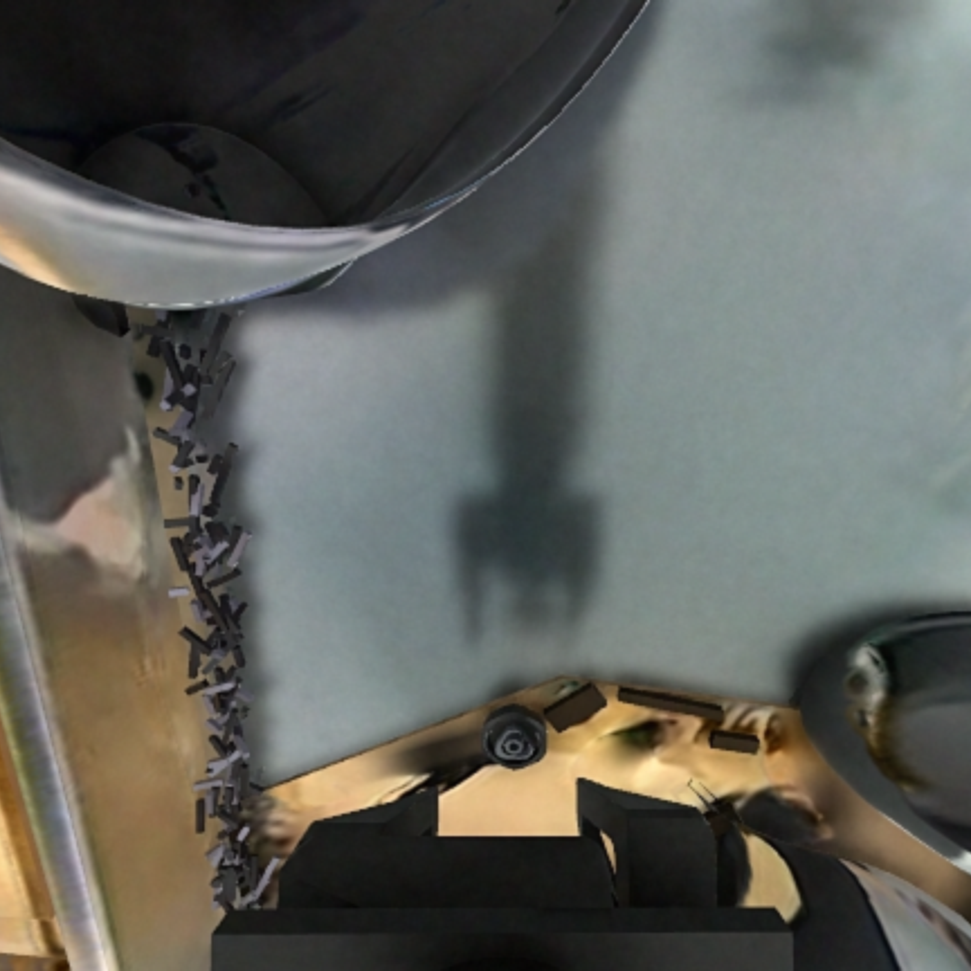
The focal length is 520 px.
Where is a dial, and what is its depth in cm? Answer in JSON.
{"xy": [524, 736], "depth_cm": 22.6}
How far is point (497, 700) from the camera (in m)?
0.238
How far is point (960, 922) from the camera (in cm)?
22.8
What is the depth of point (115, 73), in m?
0.145
